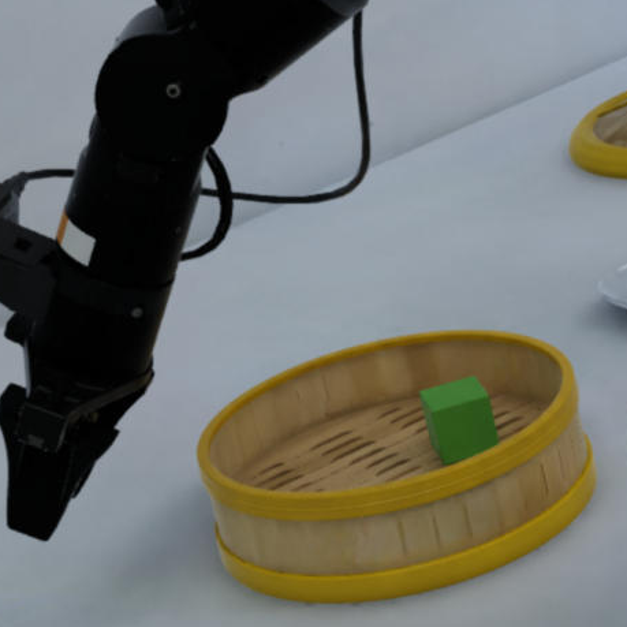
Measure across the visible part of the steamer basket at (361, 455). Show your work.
Actual size ~ 20.0 cm
Edges: (214, 512), (581, 422)
Apparent size = sqrt((581 - 214)**2 + (512 - 422)**2) = 378 px
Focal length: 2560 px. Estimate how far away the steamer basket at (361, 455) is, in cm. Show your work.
Depth = focal length * actual size / apparent size = 2560 * 20.0 / 378 = 135.4 cm
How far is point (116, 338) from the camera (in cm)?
116.3
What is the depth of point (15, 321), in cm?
119.4
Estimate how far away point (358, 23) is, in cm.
116.0
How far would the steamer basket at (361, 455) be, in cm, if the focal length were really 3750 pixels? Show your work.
Depth = focal length * actual size / apparent size = 3750 * 20.0 / 378 = 198.4 cm
